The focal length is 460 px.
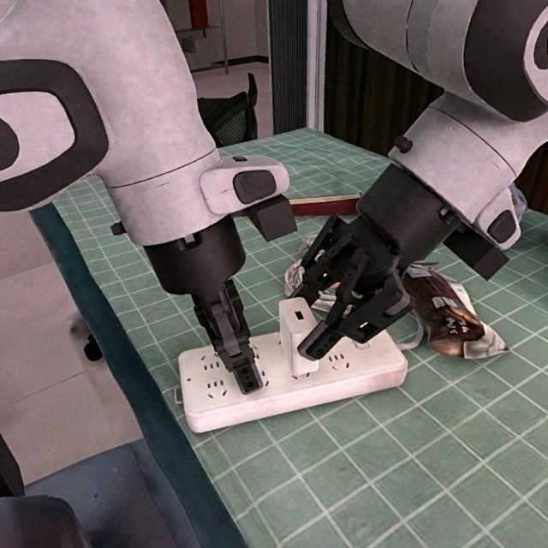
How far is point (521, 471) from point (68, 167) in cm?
42.7

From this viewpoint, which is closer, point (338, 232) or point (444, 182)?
point (444, 182)

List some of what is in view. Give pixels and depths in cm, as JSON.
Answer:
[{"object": "brown snack bag", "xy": [461, 323], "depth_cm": 50.3}, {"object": "white charger", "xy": [296, 323], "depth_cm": 40.5}]

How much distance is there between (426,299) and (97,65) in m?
0.421

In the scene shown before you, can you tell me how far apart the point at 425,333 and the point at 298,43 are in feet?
3.609

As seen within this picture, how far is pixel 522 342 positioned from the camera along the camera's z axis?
0.526 meters

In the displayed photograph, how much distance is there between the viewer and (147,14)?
0.285m

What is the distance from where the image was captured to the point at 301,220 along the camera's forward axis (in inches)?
31.47

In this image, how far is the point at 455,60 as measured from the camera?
26.2 cm

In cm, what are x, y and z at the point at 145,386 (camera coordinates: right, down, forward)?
(-13.9, 12.1, 49.5)

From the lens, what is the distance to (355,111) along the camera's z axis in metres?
1.213

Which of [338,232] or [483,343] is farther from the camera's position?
[483,343]

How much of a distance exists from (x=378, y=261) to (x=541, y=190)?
65.3 cm

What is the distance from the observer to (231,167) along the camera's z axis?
330 mm

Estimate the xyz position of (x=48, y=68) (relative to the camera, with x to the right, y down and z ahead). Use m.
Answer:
(-0.131, -0.120, 0.268)

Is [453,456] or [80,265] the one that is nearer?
[453,456]

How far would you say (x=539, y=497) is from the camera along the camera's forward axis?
376 mm

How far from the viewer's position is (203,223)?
0.329m
